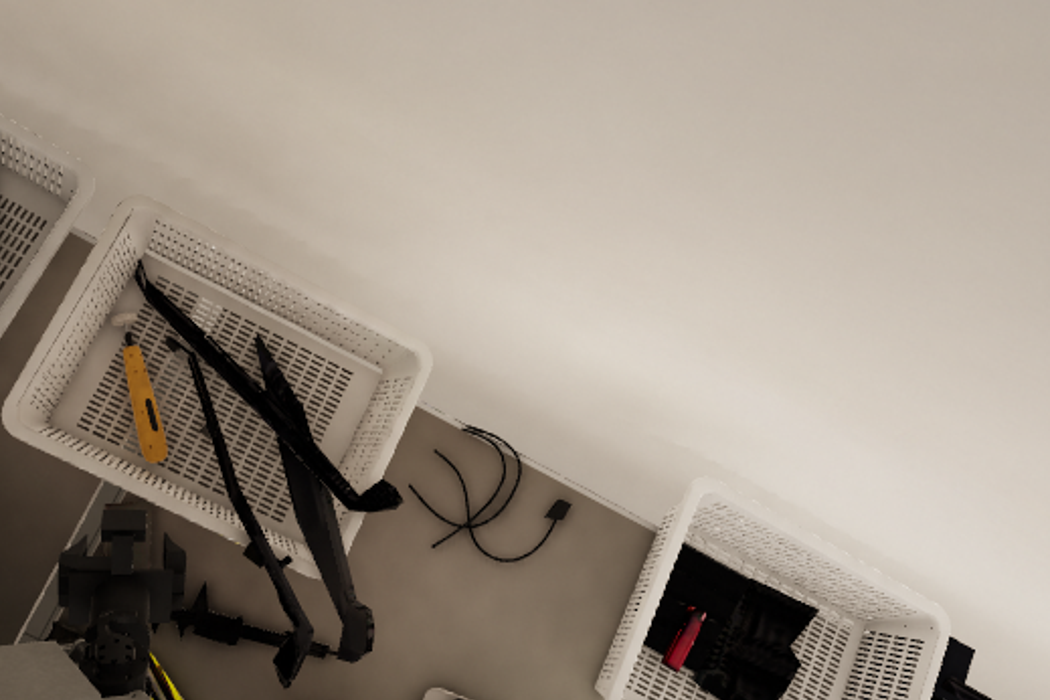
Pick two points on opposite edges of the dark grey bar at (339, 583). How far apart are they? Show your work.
Real span ≈ 22.1 cm
Edges: (304, 463), (361, 659)
Span in the image = √((361 − 304)² + (659 − 463)²) = 204 px
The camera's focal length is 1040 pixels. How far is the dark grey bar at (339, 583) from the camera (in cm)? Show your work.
Distance from the camera = focal length × real span / span in the image = 1040 × 22.1 / 204 = 112.7 cm
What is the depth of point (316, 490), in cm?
113.7
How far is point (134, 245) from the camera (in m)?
1.174
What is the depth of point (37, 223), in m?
1.197
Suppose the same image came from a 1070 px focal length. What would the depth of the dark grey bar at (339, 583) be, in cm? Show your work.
Distance from the camera = focal length × real span / span in the image = 1070 × 22.1 / 204 = 115.9 cm
